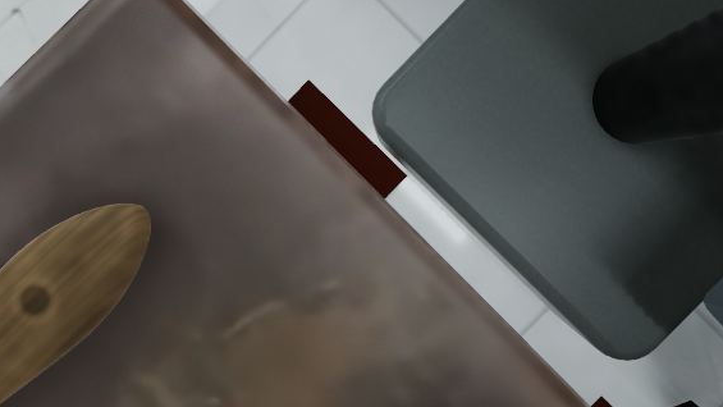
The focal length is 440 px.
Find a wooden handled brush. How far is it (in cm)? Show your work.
Position in the image: (82, 269)
Edge pixels: (12, 257), (82, 340)
Size in the image = √((82 - 12)² + (340 - 257)²) = 109 px
Physical size ≈ 2.4 cm
Distance from the camera = focal length · physical size / size in the image = 440 · 2.4 / 109 = 9.7 cm
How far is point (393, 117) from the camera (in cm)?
64.9
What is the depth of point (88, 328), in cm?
10.0
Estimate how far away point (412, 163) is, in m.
0.657
